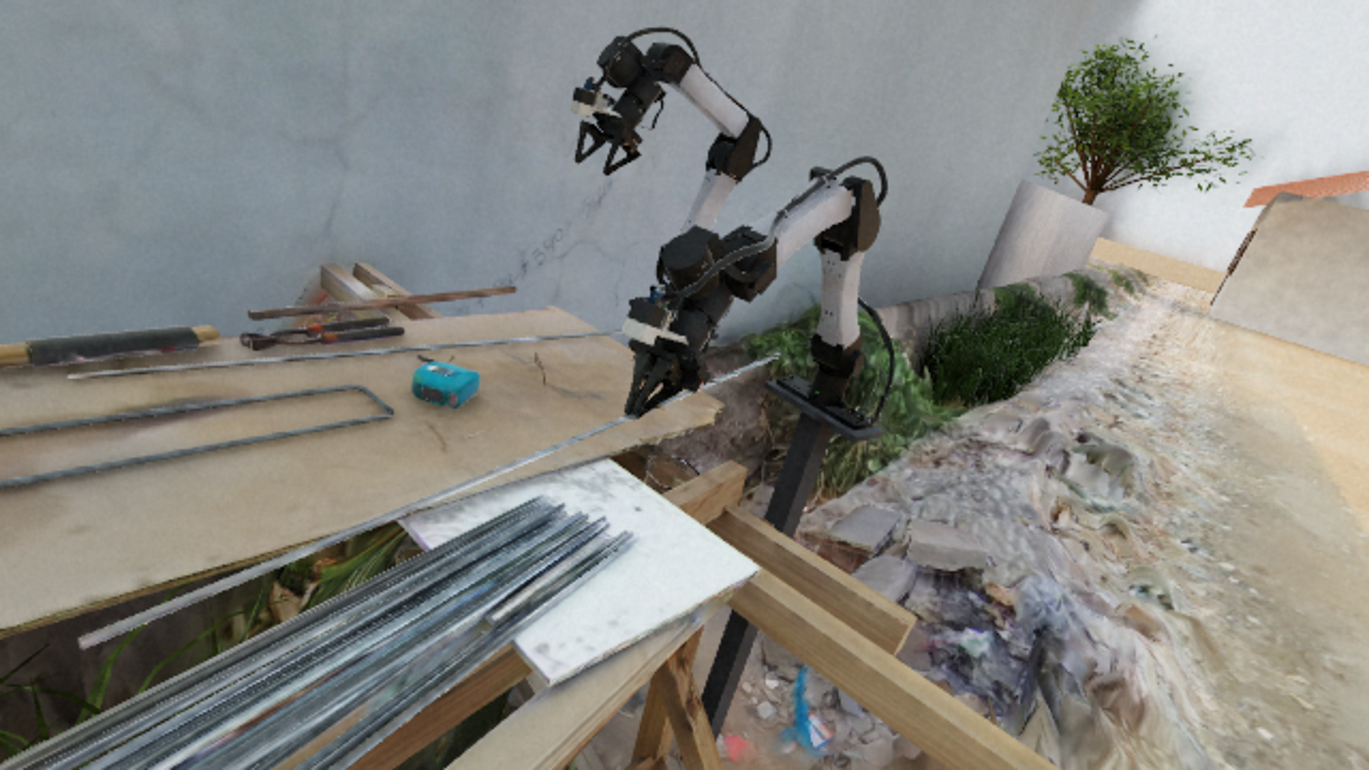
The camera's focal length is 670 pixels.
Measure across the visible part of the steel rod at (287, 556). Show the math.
True span ~ 50.7 cm
Edges: (79, 644), (632, 413)
Apparent span = sqrt((632 - 79)**2 + (644 - 413)**2) = 599 px
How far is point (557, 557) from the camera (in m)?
0.686
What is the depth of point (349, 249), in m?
1.622
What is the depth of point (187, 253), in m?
1.362
